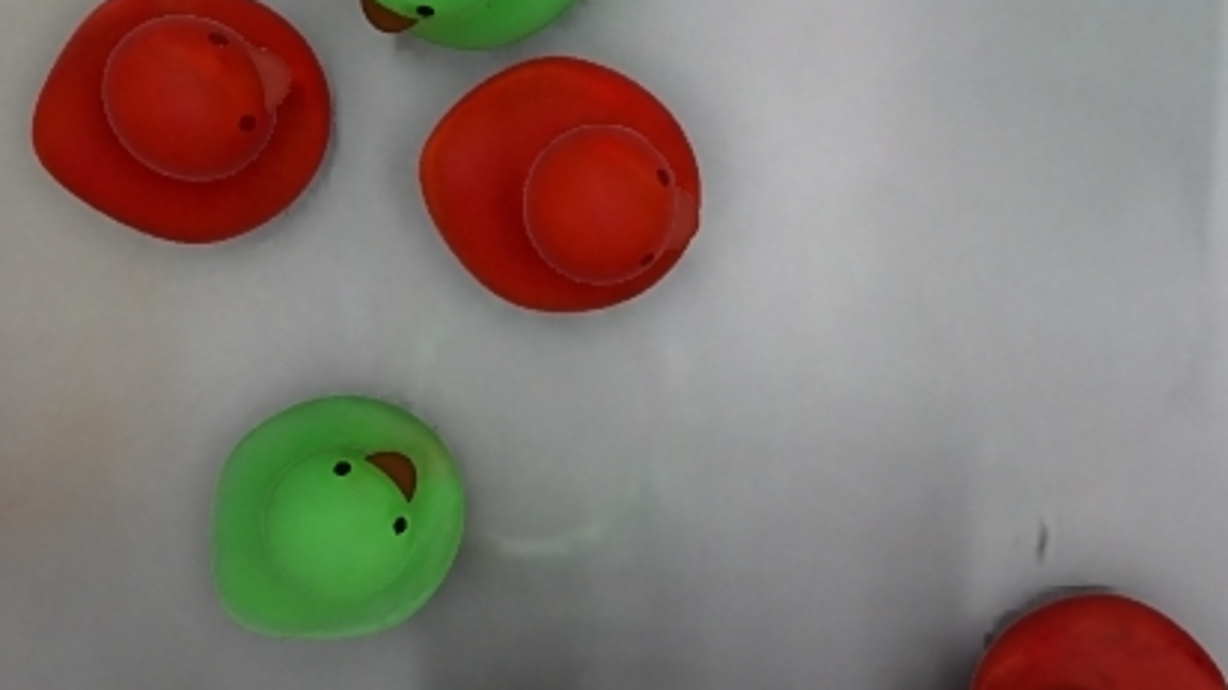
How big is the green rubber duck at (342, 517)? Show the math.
Physical size ≈ 4.9 cm
Edges: (211, 517), (463, 517)
Size in the image = 463 - 211 = 252 px
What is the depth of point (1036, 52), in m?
0.242
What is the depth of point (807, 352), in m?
0.253
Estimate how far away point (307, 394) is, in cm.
25.4
